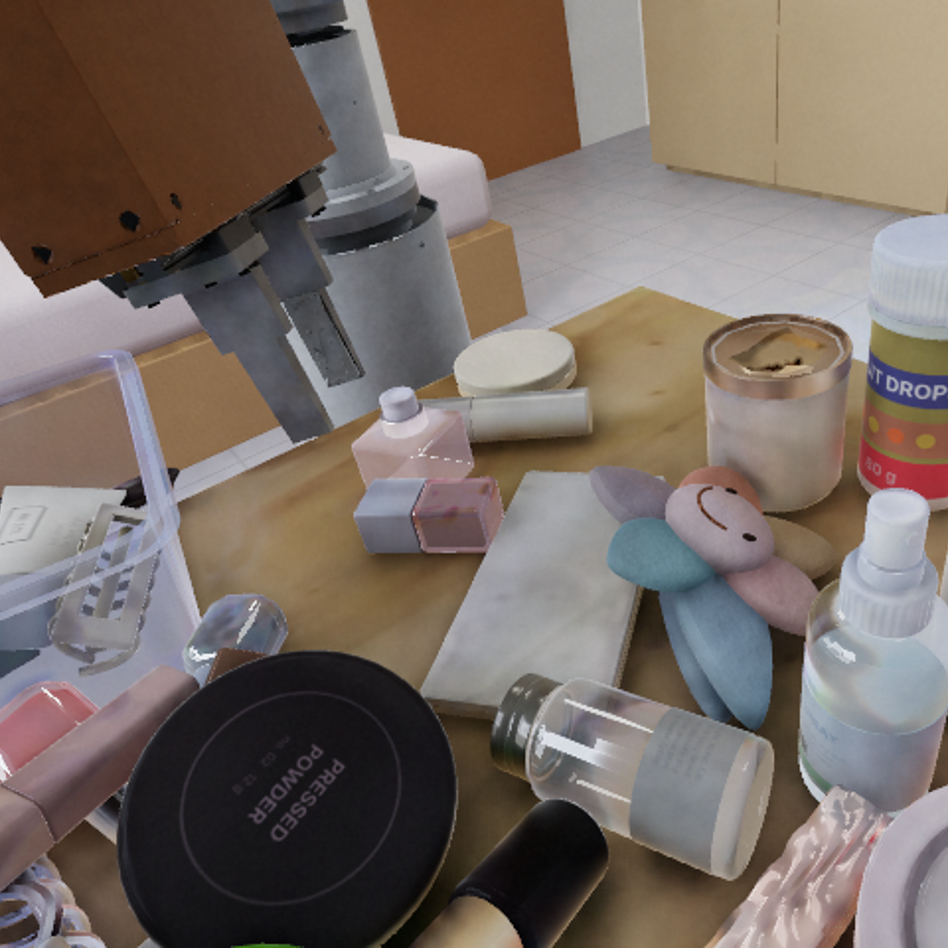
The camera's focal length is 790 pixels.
(1) Tell me if the clear bottle at (704, 777) is wider than 0.63in. (Y/N)
Solution: Y
(2) What does the clear bottle at (704, 777) measure lengthwise?
Solution: It measures roughly 2.7in.
(3) Say which is more distant from the camera: the grey cylinder tube at (546, 415) or the dark round compact at (313, 759).
Solution: That's the grey cylinder tube.
(4) If I'm looking through this camera, how far away is the small bottle at (453, 508)?
Solution: Maybe 13.7in.
